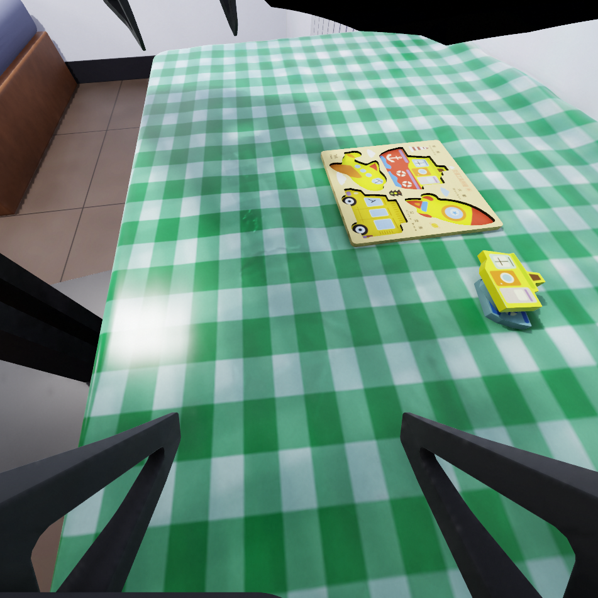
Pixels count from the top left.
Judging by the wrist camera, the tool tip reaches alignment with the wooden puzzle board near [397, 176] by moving up.
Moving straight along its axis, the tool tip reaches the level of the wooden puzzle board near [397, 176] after 10.2 inches.
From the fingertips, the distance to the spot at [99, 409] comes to 7.2 inches.
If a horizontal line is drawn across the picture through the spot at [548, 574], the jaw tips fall above it.
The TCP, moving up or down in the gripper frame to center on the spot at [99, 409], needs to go 1.9 inches down.
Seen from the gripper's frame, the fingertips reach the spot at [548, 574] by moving 6.4 inches to the right, 4.7 inches down and 0.7 inches forward.
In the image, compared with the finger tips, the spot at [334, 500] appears lower.
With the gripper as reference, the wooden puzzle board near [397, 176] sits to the right.
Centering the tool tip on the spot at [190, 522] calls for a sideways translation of 2.6 inches to the left.
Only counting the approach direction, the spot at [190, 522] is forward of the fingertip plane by 1.4 inches.
